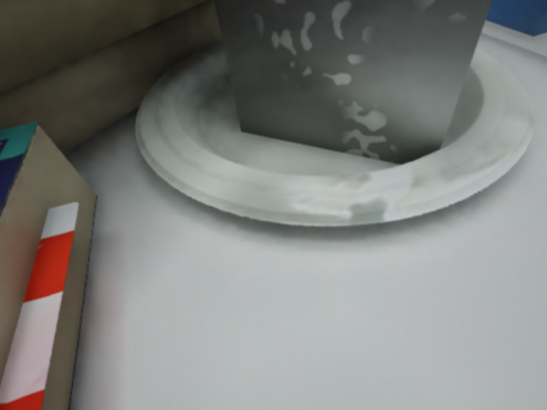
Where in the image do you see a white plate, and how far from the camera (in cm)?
(195, 124), 19.1 cm

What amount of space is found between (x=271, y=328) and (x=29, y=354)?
2.66 inches

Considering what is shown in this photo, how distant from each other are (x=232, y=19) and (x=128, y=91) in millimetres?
112

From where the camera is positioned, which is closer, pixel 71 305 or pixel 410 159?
pixel 71 305

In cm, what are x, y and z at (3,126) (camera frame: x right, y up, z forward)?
(-14.0, 4.1, 16.3)

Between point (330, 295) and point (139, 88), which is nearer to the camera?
point (330, 295)

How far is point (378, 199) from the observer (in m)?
0.122

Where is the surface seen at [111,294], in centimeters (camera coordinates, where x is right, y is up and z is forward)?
(-6.4, -3.5, 12.4)

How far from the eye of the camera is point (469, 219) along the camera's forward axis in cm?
13.0

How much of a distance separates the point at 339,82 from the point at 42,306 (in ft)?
0.445

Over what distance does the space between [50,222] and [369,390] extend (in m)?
0.121

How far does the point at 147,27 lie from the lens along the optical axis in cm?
21.0

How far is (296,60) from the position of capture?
13.8 cm

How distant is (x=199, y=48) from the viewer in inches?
10.00

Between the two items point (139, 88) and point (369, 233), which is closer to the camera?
point (369, 233)

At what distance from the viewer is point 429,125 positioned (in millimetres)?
132

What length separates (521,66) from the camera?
0.212 meters

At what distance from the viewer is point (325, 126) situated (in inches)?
6.17
